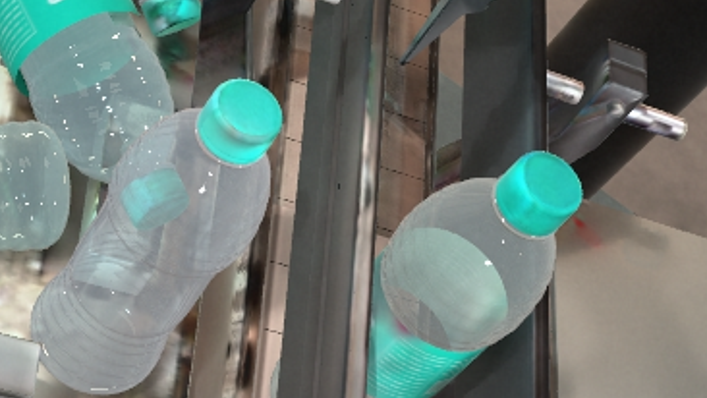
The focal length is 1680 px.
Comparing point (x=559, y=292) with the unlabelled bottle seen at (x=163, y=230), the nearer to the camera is the unlabelled bottle seen at (x=163, y=230).
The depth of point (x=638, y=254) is 45.3 inches.
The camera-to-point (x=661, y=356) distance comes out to 43.8 inches.
